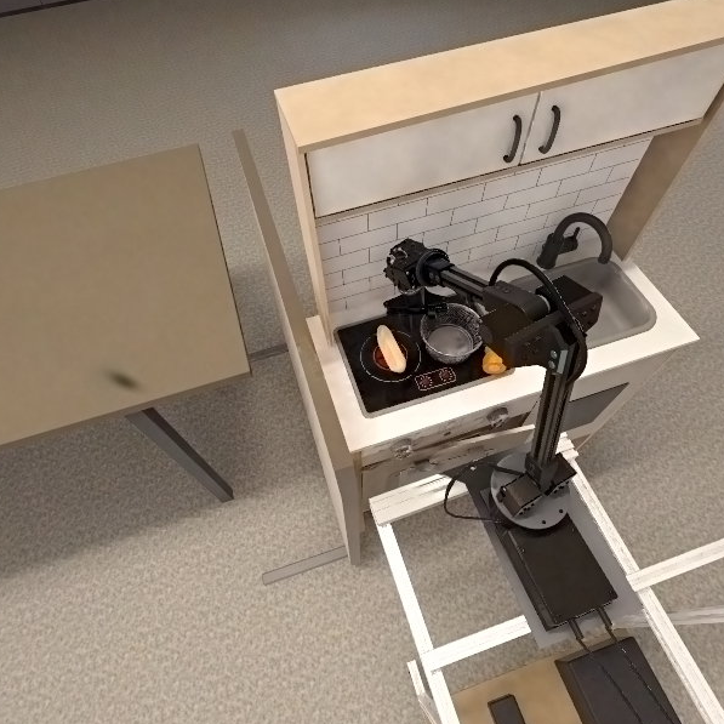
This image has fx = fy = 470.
In this image, the depth of the beige elongated block near (388, 349) is roughly 2.7 feet.
In this image, the depth of the grey mesh basket near (445, 340) is roughly 2.8 feet.
In this image, the depth of the spot at pixel (227, 611) is roughly 4.1 feet.
In this image, the depth of the spot at pixel (285, 250) is roughly 6.3 feet.
In this image, the depth of the spot at pixel (226, 159) is roughly 7.3 feet.
